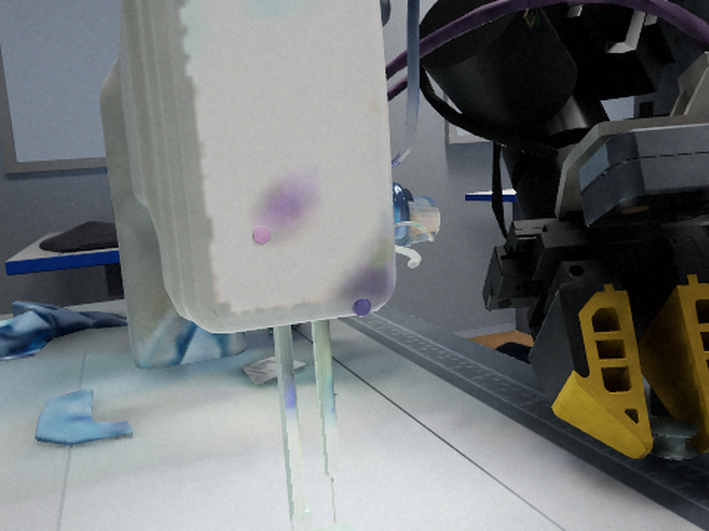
more distant: pixel <118, 452> or the white paper tag seen at <268, 365> = the white paper tag seen at <268, 365>
greater camera distance (the grey-green bobbin seen at <672, 449>, pixel <166, 105>) = the grey-green bobbin seen at <672, 449>
the light blue offcut seen at <74, 428> ↔ the white paper tag seen at <268, 365> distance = 14.3 centimeters
nearer item, pixel <647, 400> vs the light blue offcut seen at <74, 428> = the light blue offcut seen at <74, 428>
Euclidean distance the grey-green bobbin seen at <672, 449> to pixel <253, 64> = 21.2 centimeters
which nearer pixel <160, 472> or pixel <207, 134> = pixel <207, 134>
